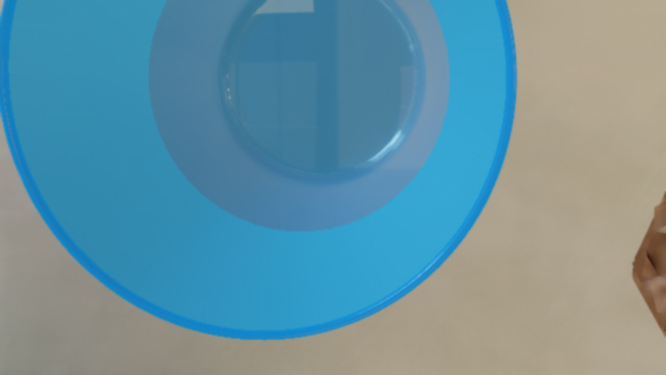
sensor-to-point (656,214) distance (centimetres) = 6.7
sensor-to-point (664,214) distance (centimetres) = 6.6
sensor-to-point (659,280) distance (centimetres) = 6.6
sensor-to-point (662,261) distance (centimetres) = 6.7
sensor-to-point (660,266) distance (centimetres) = 6.7
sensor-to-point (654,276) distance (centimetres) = 6.8
